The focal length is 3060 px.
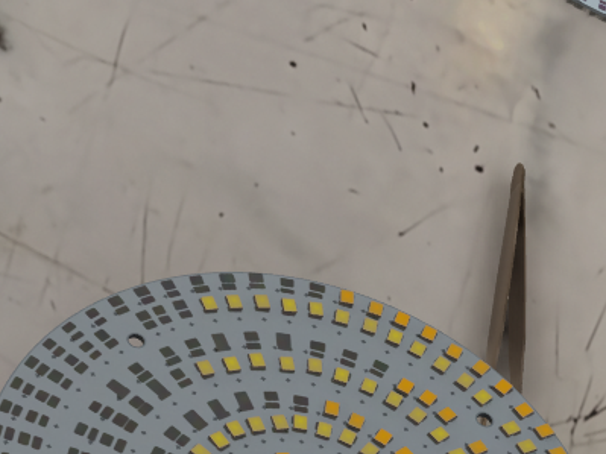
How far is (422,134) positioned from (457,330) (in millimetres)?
67

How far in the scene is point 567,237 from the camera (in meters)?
0.820

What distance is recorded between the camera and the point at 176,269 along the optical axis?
75.2 cm

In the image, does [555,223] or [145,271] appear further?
[555,223]

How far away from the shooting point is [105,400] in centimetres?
60.3

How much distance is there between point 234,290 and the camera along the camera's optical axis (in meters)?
0.632

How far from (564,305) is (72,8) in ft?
0.494

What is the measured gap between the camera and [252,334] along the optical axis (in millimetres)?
625

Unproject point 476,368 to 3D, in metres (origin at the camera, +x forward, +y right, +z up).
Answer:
(0.635, 0.036, -0.029)

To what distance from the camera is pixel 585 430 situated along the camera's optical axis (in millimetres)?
776

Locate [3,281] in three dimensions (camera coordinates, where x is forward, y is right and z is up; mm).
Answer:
(726, -71, -13)

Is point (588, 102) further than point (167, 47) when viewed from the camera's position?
Yes

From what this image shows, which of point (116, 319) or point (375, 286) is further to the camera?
point (375, 286)

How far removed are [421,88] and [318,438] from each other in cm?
23.8

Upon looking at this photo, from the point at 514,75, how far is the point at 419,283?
0.094 metres

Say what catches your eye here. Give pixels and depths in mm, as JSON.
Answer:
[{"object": "tweezers", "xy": [515, 271], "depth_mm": 797}]

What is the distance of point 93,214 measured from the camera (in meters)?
0.752

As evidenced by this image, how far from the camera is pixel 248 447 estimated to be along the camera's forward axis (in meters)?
0.605
